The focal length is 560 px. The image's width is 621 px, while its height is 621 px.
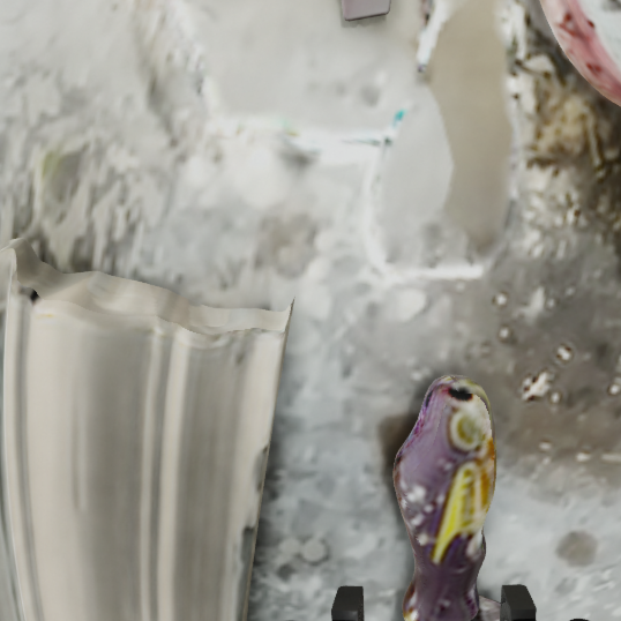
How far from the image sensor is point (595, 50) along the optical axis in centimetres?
14.6

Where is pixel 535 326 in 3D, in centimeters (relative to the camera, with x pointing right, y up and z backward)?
(7.8, -0.4, -18.5)

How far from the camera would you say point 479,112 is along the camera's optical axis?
0.561 feet

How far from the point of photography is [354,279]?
178 millimetres

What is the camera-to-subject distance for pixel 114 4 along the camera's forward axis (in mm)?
157

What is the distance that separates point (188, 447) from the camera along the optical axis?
16.1 centimetres

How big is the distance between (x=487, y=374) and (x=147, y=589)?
0.140 metres

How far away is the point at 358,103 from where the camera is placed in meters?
0.168

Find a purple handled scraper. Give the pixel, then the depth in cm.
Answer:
(451, 610), 17.7 cm

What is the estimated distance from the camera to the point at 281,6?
0.529 ft

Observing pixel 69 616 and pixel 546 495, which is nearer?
pixel 69 616

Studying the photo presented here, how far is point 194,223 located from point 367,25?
8.2 centimetres

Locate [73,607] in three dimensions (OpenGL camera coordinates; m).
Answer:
(-0.085, -0.094, -0.161)

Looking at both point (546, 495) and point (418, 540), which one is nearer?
point (418, 540)

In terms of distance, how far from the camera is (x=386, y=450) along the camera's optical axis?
0.621 feet

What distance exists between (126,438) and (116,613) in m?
0.065

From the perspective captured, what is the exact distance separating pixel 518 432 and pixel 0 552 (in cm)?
19.9
